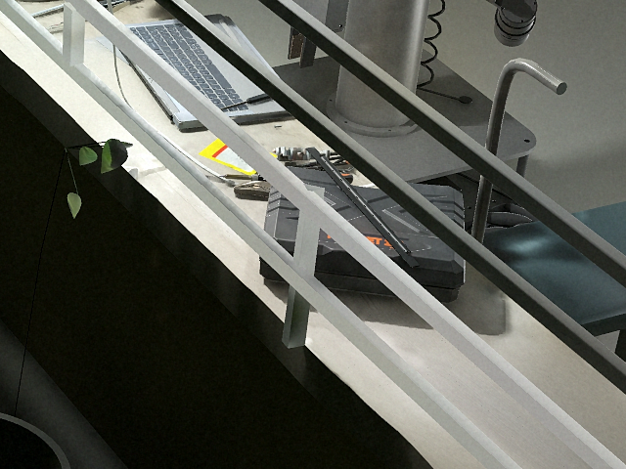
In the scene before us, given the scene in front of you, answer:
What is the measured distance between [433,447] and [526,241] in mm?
952

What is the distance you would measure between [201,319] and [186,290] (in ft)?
0.190

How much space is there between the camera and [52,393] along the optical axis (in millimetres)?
3684

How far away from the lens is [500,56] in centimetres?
490.2

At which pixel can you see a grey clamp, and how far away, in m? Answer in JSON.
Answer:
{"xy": [290, 152], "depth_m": 3.253}

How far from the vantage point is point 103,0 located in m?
3.725

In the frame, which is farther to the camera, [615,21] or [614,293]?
[615,21]

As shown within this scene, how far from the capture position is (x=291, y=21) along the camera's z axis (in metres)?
2.643

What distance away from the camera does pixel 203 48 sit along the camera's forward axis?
3.586m

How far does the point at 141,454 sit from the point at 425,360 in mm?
777

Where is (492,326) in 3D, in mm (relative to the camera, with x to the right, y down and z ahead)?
(272, 140, 2974)

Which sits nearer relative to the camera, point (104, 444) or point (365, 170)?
point (365, 170)

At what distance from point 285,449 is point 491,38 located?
7.126 ft

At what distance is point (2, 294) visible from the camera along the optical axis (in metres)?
3.826

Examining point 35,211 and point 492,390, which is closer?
point 492,390

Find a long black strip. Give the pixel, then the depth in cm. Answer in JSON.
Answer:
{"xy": [383, 233], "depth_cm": 301.3}

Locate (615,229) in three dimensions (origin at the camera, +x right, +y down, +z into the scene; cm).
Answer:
(56.5, -1.0, 366.6)

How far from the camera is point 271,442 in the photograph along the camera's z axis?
306.4cm

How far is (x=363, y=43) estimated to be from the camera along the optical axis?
3820 millimetres
